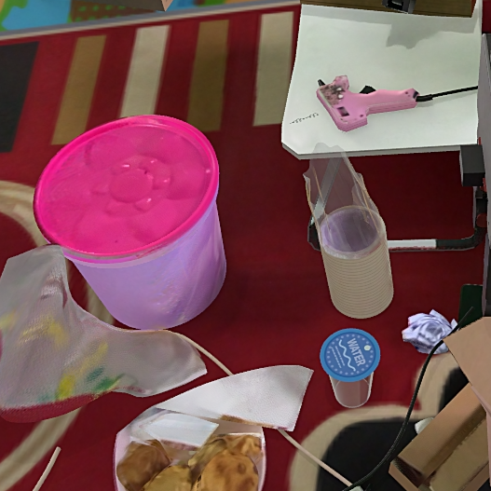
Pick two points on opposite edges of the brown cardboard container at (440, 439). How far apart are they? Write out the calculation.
Real size: about 4.4 cm
Edge pixels: (426, 425), (452, 450)
Size in pixels = sqrt((452 - 426)^2 + (450 - 425)^2) = 36 px
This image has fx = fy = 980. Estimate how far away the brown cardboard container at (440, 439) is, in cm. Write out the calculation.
Distance = focal length * real size / size in pixels = 980 * 4.4 / 36 = 119.8 cm
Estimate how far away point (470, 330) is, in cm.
112.6
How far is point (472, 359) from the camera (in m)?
1.13
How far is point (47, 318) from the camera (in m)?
1.31
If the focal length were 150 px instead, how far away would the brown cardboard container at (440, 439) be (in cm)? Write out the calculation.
Distance = focal length * real size / size in pixels = 150 * 4.4 / 36 = 18.3 cm
